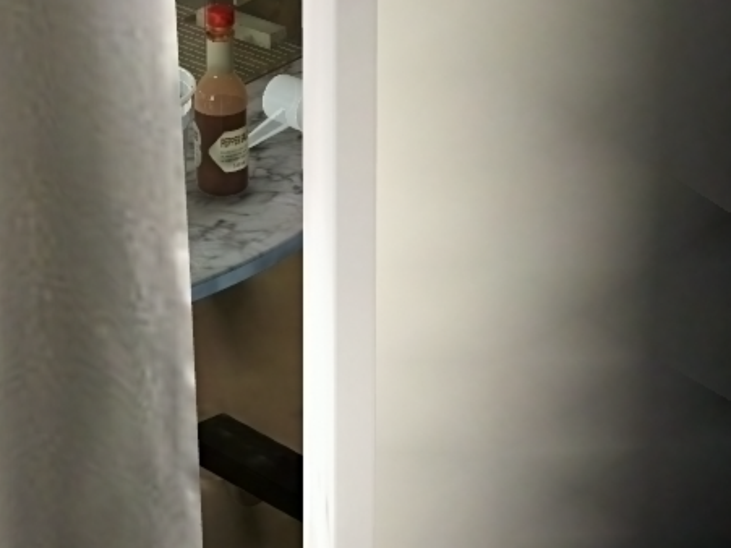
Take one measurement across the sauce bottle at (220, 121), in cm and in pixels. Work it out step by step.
Real size ≈ 15.8 cm
Opposite edges: (218, 27), (222, 195)
Size in pixels = √((222 − 218)² + (195 − 27)²) = 168 px
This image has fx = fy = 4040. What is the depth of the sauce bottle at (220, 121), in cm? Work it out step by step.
Distance = focal length × real size ÷ size in pixels = 4040 × 15.8 ÷ 168 = 380.0 cm
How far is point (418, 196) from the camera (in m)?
2.248
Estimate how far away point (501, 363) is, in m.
2.298
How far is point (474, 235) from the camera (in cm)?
226.2
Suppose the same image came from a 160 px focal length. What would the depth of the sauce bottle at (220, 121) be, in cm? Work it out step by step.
Distance = focal length × real size ÷ size in pixels = 160 × 15.8 ÷ 168 = 15.0 cm
